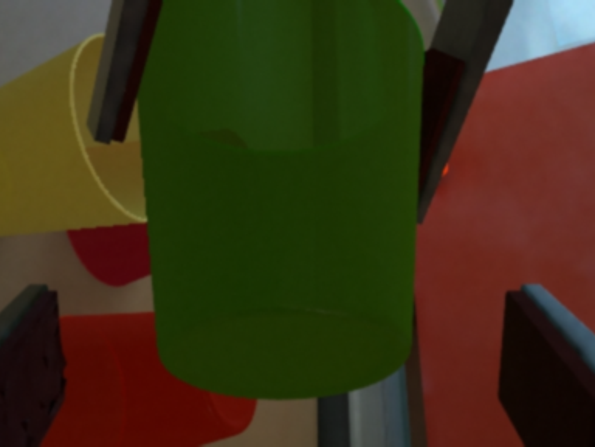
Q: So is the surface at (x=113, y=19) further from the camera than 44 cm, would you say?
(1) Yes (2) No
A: (2)
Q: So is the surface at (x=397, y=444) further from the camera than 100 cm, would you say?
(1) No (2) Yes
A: (1)
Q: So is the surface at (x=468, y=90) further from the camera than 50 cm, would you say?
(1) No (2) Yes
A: (1)
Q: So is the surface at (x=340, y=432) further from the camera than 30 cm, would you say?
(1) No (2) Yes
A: (2)
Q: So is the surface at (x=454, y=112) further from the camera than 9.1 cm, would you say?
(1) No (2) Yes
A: (2)
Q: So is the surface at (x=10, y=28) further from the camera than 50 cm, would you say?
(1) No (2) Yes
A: (1)
